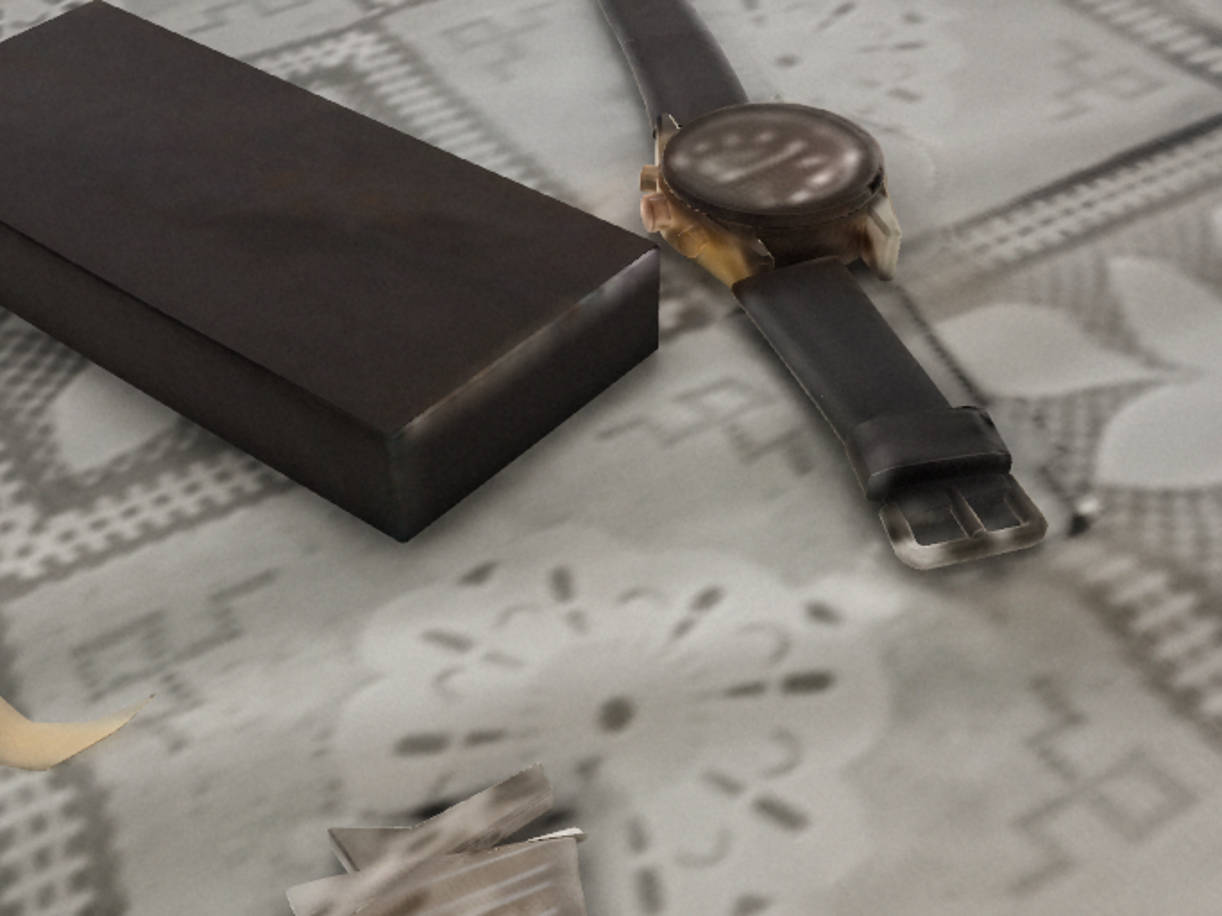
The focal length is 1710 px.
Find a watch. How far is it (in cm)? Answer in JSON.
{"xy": [766, 229], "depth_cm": 31.3}
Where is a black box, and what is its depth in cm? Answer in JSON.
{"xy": [358, 253], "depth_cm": 29.0}
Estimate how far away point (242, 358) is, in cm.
27.0
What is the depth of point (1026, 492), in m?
0.269
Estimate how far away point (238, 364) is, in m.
0.271
